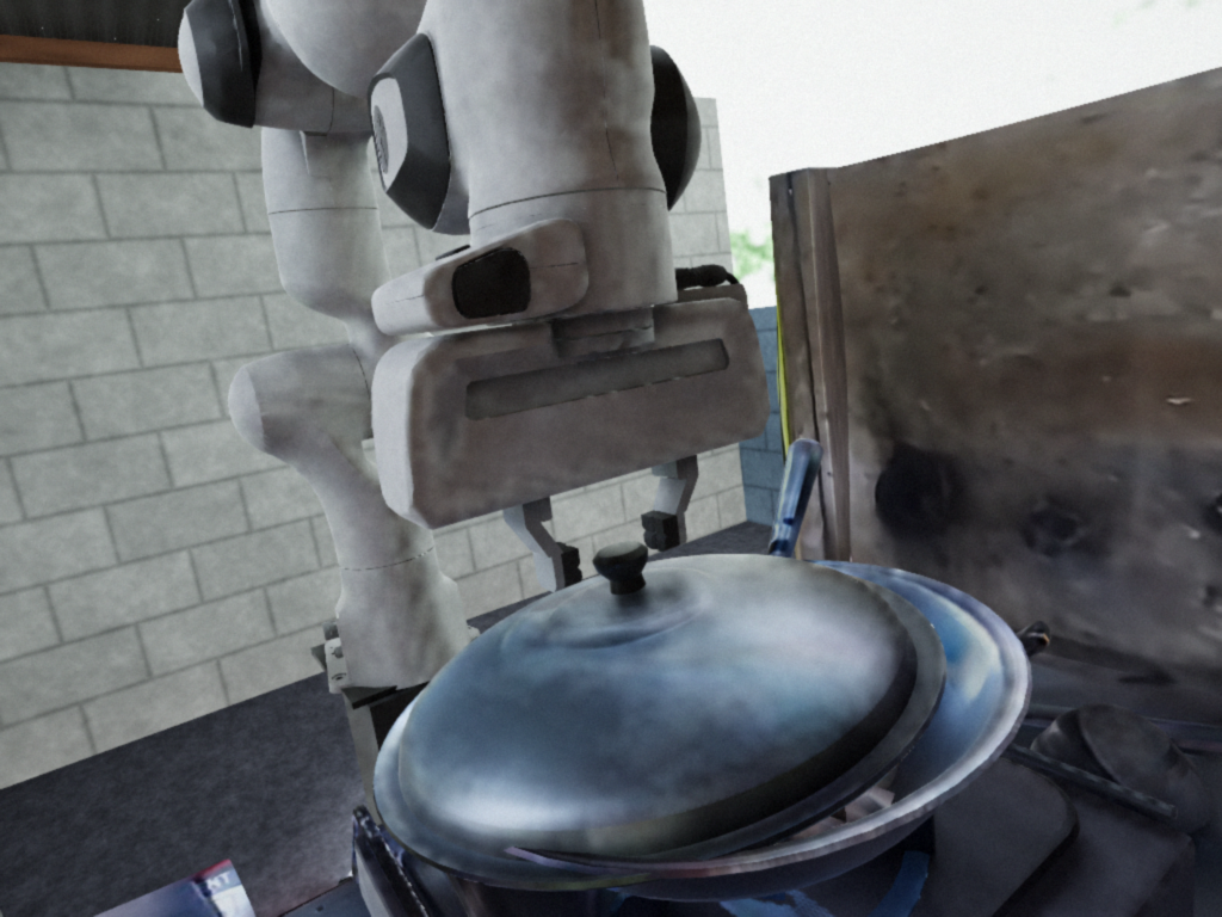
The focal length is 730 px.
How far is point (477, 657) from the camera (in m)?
0.35
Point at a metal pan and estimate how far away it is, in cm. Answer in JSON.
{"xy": [942, 770], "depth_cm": 30.1}
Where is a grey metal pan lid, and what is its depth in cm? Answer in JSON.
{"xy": [723, 682], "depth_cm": 27.5}
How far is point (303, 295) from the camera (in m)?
0.75
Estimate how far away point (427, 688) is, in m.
0.36
